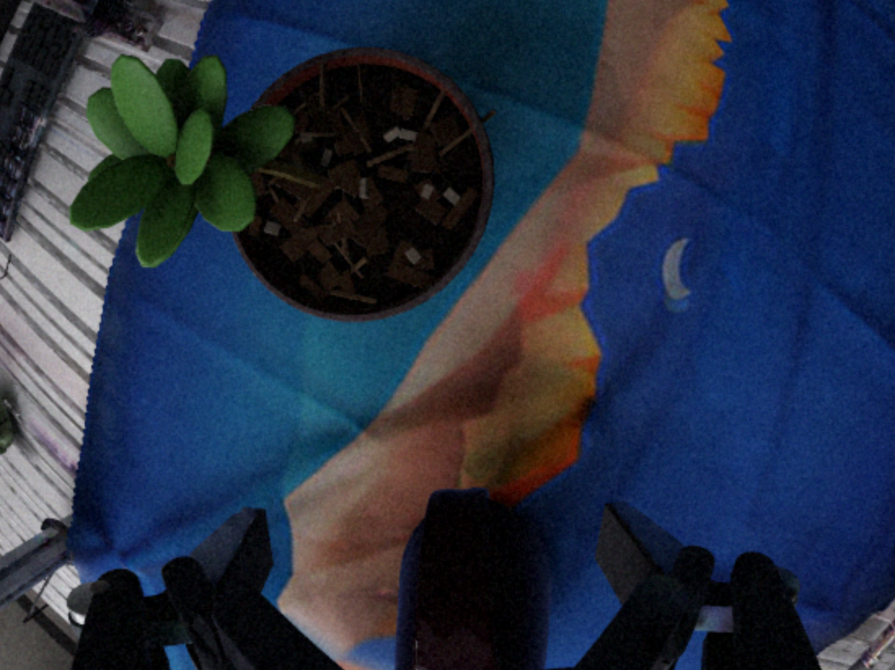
How far should the fingers shift up or down, in the wrist frame, to be in line with the plant at 369,196? No need to be exact.
Answer: 10 cm up
How far must the fingertips go to be at pixel 569,357? No need to be exact.
Answer: 16 cm
Need to align with pixel 886,93: what's my horizontal and vertical correction? No need to be exact.
Answer: 37 cm to the right, 22 cm up
How far should the end effector advance along its axis to be level with the plant at 369,196? No need to be exact.
Answer: 5 cm
